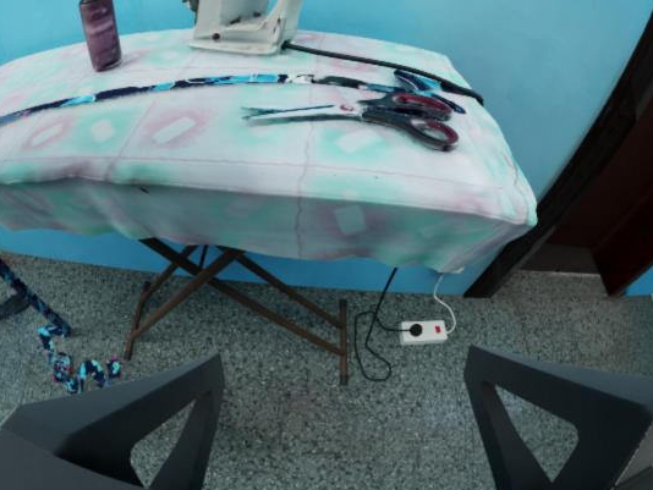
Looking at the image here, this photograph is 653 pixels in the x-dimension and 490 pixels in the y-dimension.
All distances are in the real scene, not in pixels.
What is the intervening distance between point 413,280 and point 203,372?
3.465ft

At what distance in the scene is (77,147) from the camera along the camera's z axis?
0.222 metres

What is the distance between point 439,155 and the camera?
25.9 centimetres

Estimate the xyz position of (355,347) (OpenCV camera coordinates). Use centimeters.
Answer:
(9.1, 32.6, 100.8)

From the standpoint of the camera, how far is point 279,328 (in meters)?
1.026

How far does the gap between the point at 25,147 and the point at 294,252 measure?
0.981ft

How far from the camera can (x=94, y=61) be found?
0.294 m

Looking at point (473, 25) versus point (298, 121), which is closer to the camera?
point (298, 121)

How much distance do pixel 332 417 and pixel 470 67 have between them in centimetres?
93.9

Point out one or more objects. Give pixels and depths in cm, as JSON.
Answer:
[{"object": "black iron cord", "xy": [471, 93], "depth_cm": 34.1}, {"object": "black sandal", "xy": [12, 307], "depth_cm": 86.7}, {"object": "purple spray bottle", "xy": [99, 11], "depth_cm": 24.8}, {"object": "scissors", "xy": [369, 108], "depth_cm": 27.6}]

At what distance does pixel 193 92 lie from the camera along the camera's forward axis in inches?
11.13

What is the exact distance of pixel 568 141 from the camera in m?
0.596

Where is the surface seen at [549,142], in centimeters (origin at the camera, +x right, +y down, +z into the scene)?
(51.0, -23.4, 60.7)

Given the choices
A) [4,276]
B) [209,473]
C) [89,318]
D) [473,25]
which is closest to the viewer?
[473,25]

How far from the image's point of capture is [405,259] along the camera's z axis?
0.304 m

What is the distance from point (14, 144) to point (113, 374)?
2.887 ft

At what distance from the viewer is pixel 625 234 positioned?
1166 millimetres

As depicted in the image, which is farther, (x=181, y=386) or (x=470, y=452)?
(x=470, y=452)
